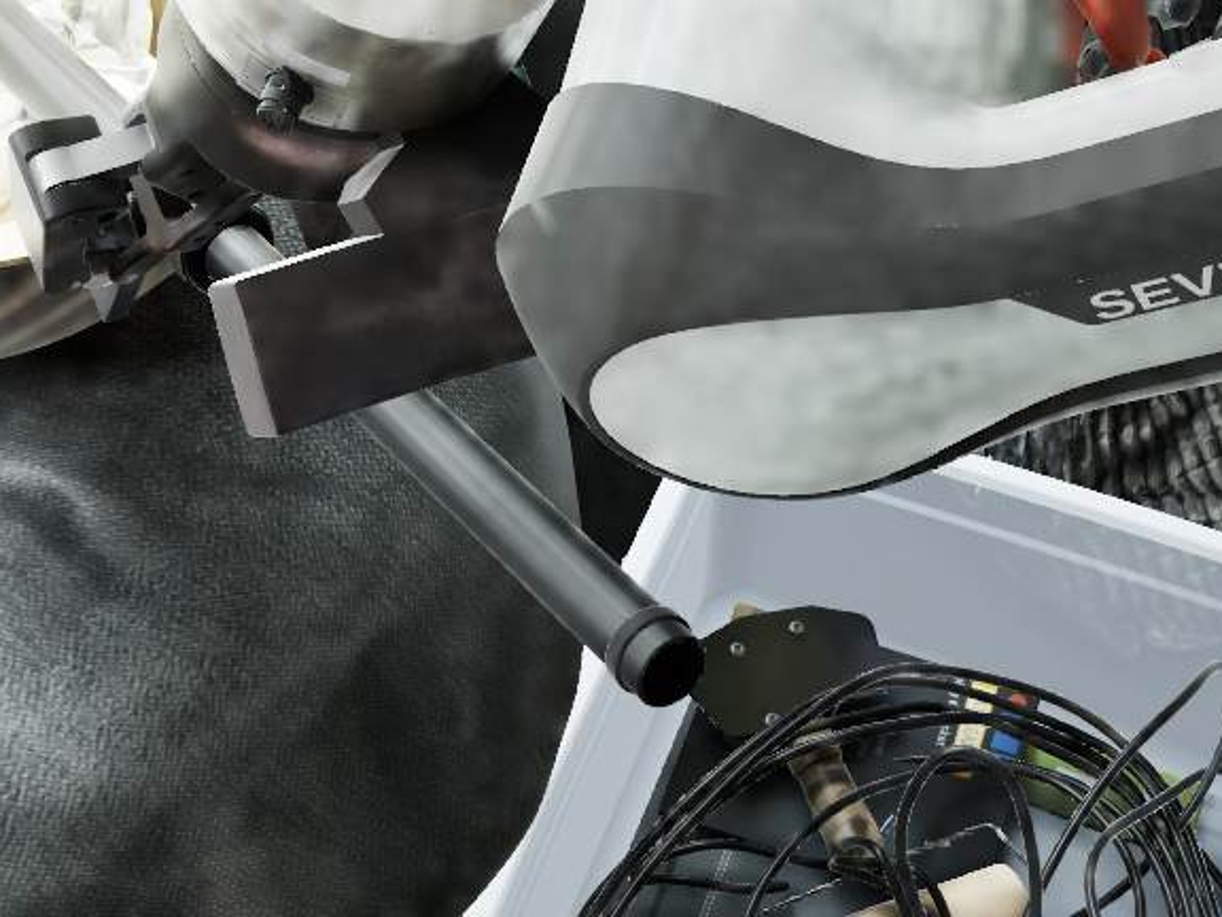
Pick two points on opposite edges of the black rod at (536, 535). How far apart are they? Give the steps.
Actual size ≈ 1.9 cm
Edge pixels: (504, 568), (561, 511)
Size in the image = √((561 − 504)² + (568 − 511)²) = 81 px
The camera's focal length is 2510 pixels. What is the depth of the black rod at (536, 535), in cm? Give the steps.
Depth = focal length × actual size / size in the image = 2510 × 1.9 / 81 = 58.9 cm
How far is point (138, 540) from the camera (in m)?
0.872
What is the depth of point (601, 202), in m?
0.436
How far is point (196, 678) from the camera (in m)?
0.857
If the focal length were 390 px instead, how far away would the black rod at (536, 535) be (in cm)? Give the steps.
Depth = focal length × actual size / size in the image = 390 × 1.9 / 81 = 9.1 cm
